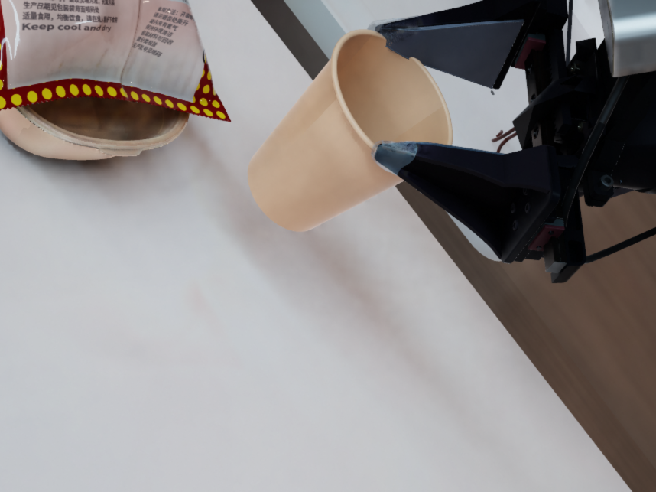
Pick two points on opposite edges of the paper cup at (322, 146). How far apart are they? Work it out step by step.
True size ~ 11.2 cm
Endpoints: (253, 198), (426, 68)
Apparent size = sqrt((426 - 253)**2 + (198 - 68)**2) = 216 px
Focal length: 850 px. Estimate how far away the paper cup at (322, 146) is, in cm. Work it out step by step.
Depth = focal length * true size / apparent size = 850 * 11.2 / 216 = 44.1 cm
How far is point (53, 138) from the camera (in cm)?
43.7
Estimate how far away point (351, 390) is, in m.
0.567
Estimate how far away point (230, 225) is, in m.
0.544
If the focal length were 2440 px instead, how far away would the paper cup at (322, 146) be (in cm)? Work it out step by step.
Depth = focal length * true size / apparent size = 2440 * 11.2 / 216 = 126.5 cm
